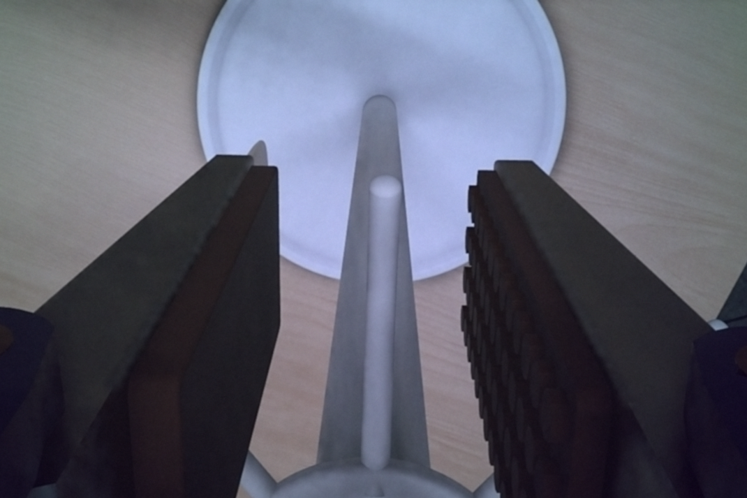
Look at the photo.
- How far do I need to slide sideways to line up with the spot at x=246, y=83?
- Left 74 mm.
- How far do I need to slide sideways to line up with the spot at x=407, y=180?
- Right 19 mm.
- How far do I need to slide sideways to line up with the spot at x=412, y=255?
- Right 24 mm.
